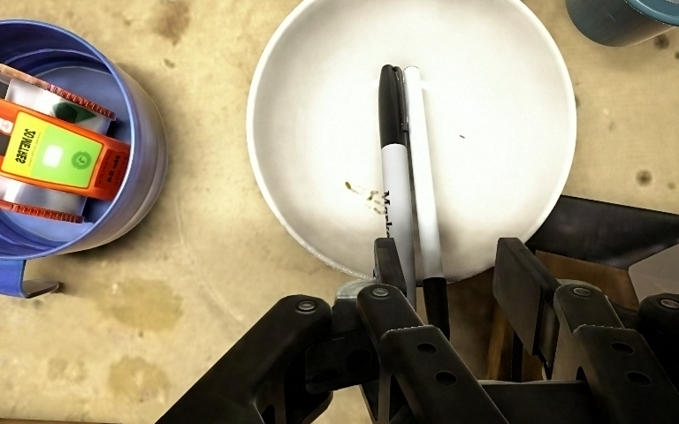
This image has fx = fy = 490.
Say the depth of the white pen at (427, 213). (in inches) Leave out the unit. 8.4
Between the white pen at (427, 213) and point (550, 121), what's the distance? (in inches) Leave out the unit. 2.8
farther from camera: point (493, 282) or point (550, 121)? point (550, 121)
